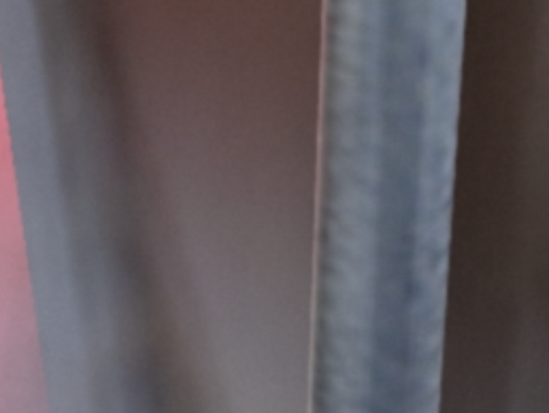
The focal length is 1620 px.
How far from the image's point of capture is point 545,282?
0.167 metres

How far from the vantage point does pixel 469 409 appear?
0.182m

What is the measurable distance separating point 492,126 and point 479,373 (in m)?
0.028

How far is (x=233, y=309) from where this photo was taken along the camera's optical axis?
23.1 centimetres

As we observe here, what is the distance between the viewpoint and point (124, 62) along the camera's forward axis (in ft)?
0.836

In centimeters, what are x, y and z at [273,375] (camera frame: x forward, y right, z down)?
(22.3, 0.0, 2.3)

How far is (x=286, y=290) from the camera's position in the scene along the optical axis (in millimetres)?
217

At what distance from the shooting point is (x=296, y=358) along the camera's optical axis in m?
0.216

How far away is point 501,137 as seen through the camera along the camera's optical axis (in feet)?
0.561

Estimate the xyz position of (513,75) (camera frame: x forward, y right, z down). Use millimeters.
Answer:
(168, 25, -13)

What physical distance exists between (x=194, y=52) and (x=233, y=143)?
1.6cm

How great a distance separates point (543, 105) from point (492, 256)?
0.063ft

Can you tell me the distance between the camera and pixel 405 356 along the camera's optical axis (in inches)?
6.15

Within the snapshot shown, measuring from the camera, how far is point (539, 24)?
0.163 metres

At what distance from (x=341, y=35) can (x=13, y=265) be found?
0.414 ft

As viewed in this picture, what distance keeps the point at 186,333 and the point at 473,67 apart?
0.088m

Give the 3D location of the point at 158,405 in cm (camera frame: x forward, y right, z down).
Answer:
(25.9, -1.9, 3.2)
